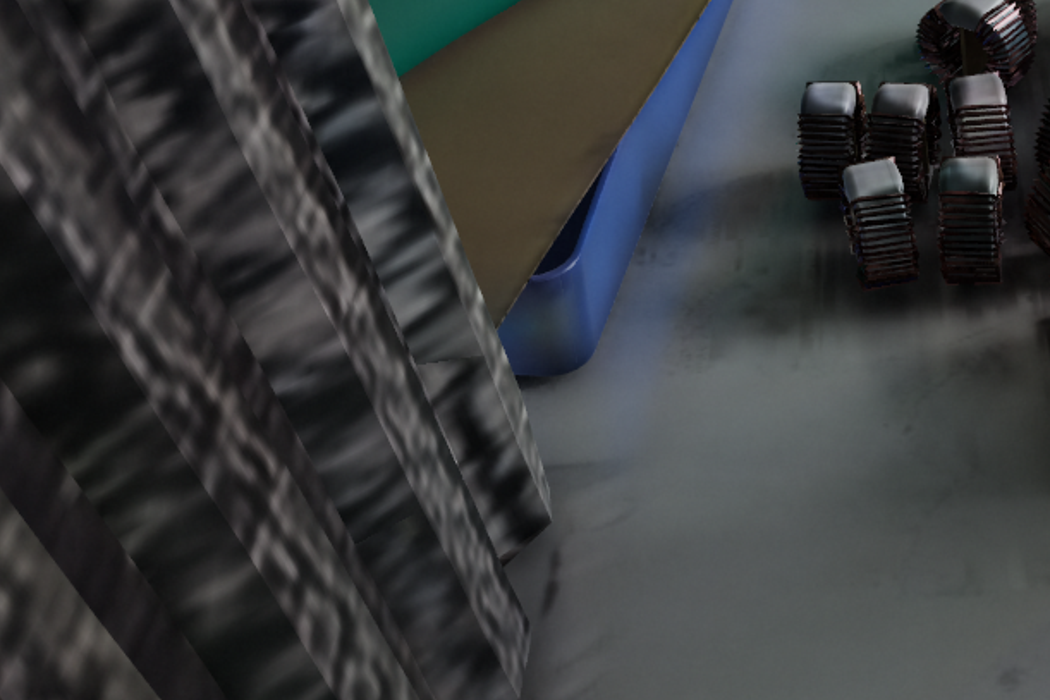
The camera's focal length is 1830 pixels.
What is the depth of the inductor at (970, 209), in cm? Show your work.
Real span ≈ 3.5 cm
Edge pixels: (969, 156), (973, 283)
Span in the image = sqrt((973 - 969)^2 + (283 - 156)^2) = 127 px
Distance = focal length * real span / span in the image = 1830 * 3.5 / 127 = 50.4 cm
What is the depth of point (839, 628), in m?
0.42
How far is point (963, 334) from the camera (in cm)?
49.7
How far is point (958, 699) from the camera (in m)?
0.40
